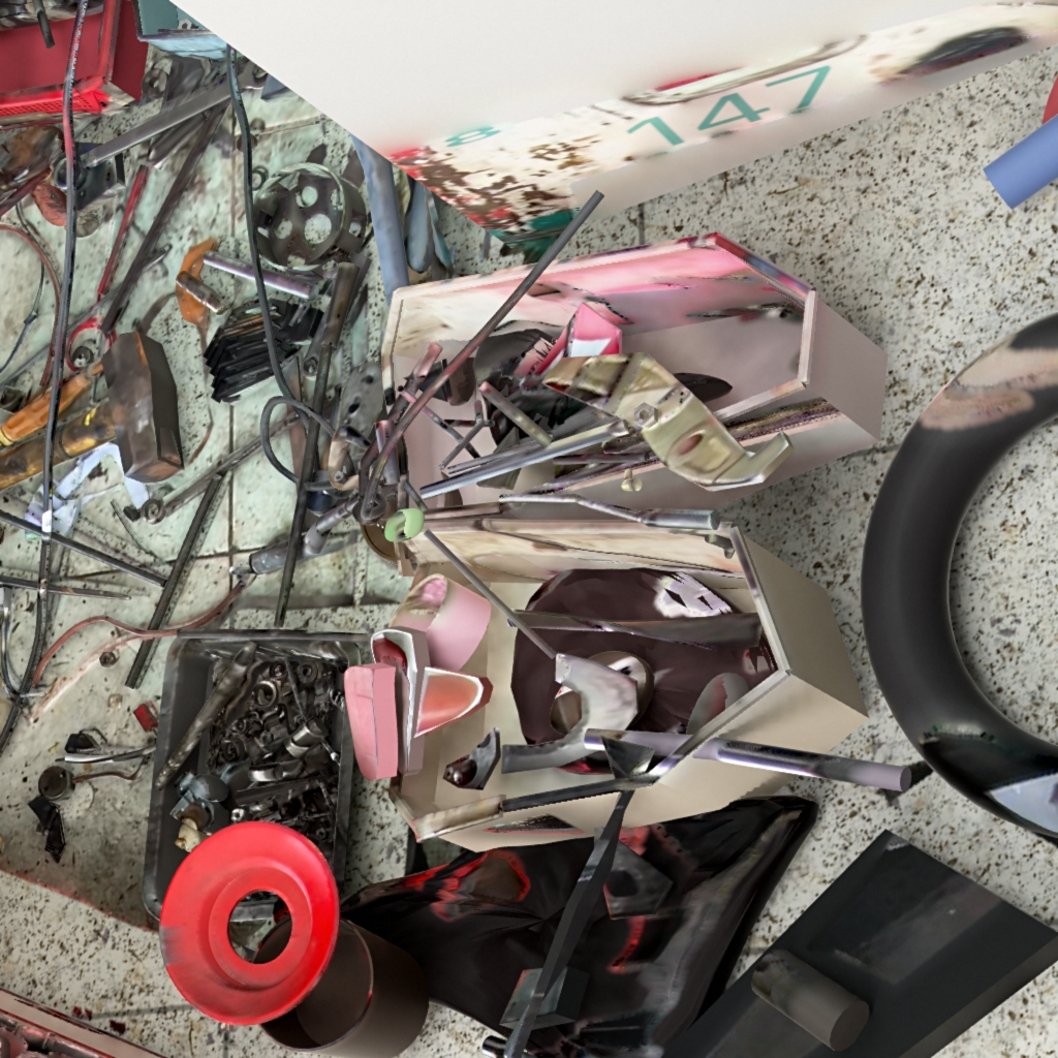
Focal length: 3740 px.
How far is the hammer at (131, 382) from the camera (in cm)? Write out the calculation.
True size ≈ 11.2 cm
Edges: (119, 452), (141, 333)
Apparent size = √((141 - 119)² + (452 - 333)²) = 121 px
Depth = focal length · true size / apparent size = 3740 · 11.2 / 121 = 346.2 cm
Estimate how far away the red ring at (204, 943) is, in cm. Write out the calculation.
True size ≈ 16.0 cm
Edges: (180, 992), (320, 852)
Apparent size = √((320 - 180)² + (992 - 852)²) = 198 px
Depth = focal length · true size / apparent size = 3740 · 16.0 / 198 = 302.2 cm
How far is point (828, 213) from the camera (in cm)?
311.2
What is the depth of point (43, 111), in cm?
347.8
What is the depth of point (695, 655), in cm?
299.4
